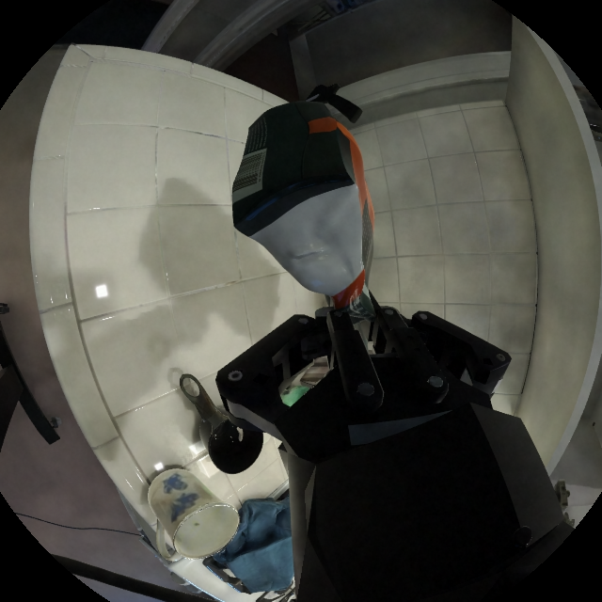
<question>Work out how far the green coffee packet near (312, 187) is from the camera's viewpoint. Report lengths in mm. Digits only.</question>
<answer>97</answer>
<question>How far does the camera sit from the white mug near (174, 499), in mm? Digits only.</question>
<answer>179</answer>
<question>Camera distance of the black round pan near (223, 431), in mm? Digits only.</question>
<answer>306</answer>
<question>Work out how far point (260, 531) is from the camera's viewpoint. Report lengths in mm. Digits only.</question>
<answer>297</answer>
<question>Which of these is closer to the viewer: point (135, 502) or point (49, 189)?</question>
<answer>point (49, 189)</answer>
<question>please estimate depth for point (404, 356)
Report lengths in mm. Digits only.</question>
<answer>87</answer>
